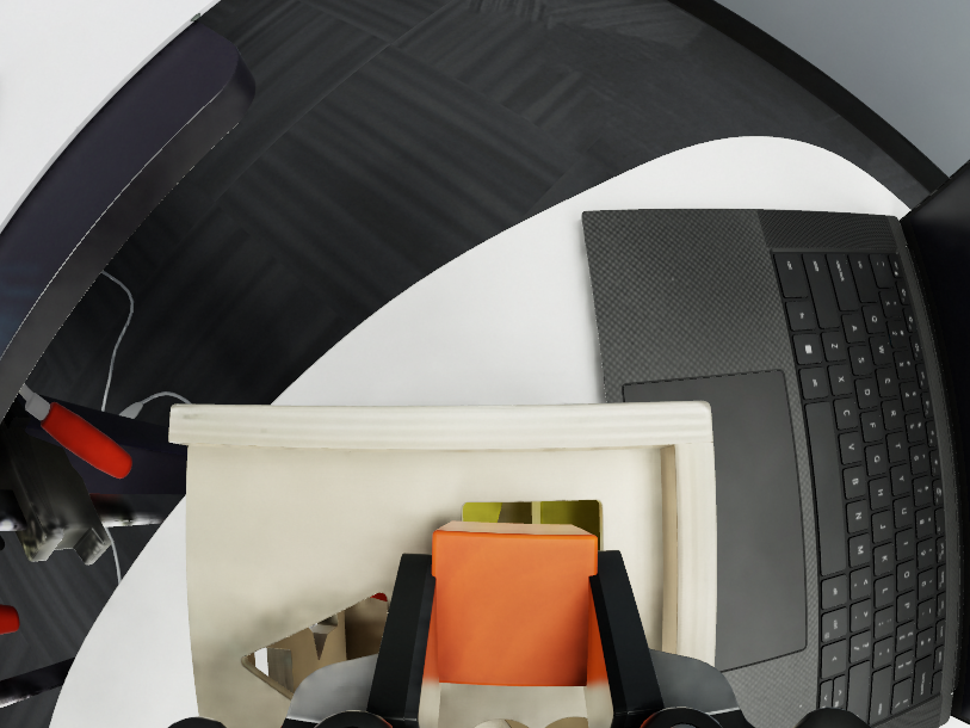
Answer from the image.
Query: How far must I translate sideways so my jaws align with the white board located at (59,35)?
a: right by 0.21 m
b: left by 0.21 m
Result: b
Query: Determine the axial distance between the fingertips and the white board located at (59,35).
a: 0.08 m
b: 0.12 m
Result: b
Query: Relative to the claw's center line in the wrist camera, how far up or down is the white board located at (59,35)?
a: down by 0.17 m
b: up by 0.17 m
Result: b
